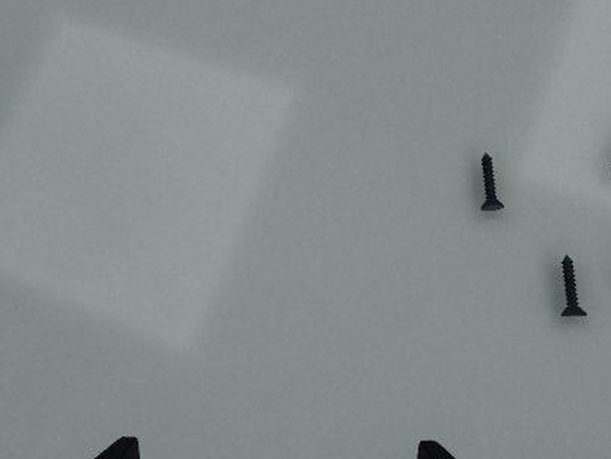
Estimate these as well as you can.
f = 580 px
Taken left-right from the claw, the small black screw located at (574, 300) is located nine centimetres to the right.
The in-plane displacement between the gripper axis and the loose screw located at (486, 163) amounts to six centimetres to the right and three centimetres up.
To point straight at the spot at pixel (483, 158), the robot's hand shifts in its camera picture up.
